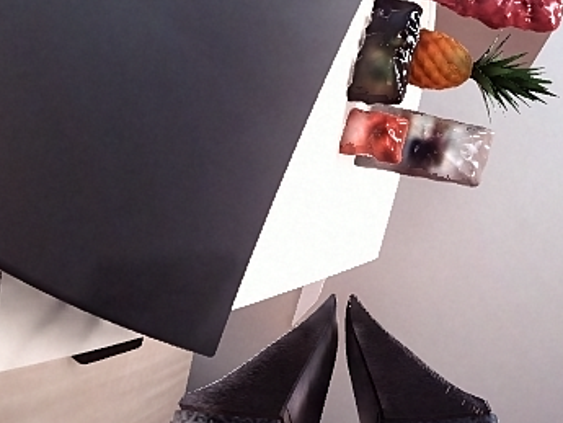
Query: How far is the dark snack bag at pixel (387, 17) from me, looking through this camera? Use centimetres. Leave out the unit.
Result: 36.7
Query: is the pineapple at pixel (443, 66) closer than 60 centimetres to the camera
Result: yes
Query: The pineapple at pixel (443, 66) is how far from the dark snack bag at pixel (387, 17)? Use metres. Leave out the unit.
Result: 0.097
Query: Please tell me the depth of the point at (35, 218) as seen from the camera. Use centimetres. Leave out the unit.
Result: 6.9
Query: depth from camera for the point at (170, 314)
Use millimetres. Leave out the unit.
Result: 126
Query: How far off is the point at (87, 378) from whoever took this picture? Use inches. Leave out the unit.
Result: 48.0
